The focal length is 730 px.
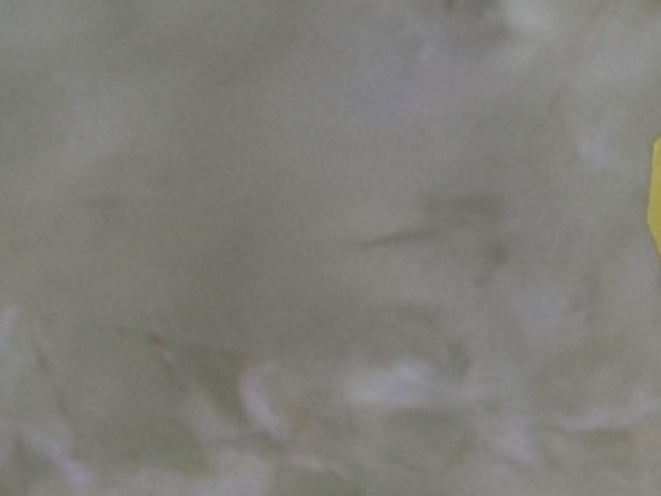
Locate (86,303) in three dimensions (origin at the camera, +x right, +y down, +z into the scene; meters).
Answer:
(-0.053, 0.013, 0.158)

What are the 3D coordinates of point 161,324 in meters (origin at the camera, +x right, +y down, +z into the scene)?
(-0.037, 0.017, 0.159)

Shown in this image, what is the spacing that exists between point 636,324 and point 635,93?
49 millimetres

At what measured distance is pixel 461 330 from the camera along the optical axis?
0.525 feet

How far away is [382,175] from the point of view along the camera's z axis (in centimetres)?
15.8

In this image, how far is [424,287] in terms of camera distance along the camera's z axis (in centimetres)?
15.9

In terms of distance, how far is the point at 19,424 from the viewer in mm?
159

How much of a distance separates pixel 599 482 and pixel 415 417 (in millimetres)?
45

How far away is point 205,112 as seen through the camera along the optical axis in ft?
0.51

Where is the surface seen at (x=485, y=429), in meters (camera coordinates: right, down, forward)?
(0.035, 0.041, 0.161)

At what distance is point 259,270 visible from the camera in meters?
0.16

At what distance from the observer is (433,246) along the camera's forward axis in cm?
15.9

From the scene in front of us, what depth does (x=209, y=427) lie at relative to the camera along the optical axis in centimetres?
16.0

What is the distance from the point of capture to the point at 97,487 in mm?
161

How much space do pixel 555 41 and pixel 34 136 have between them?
0.359 ft

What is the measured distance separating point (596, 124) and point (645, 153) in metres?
0.01
